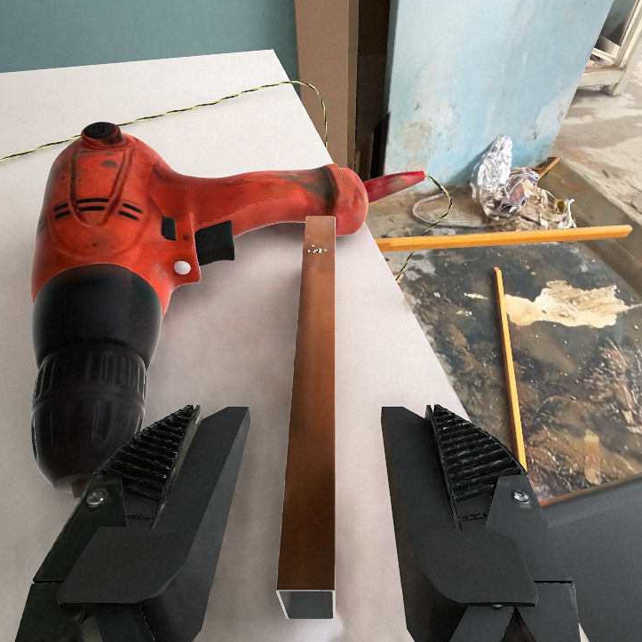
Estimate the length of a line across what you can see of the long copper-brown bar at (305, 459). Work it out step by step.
Real size ≈ 19.8 cm
Edge pixels: (305, 216), (305, 618)
Size in pixels = 618 - 216 = 402 px
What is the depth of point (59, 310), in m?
0.179
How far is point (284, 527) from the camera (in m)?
0.136
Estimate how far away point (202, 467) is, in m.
0.131
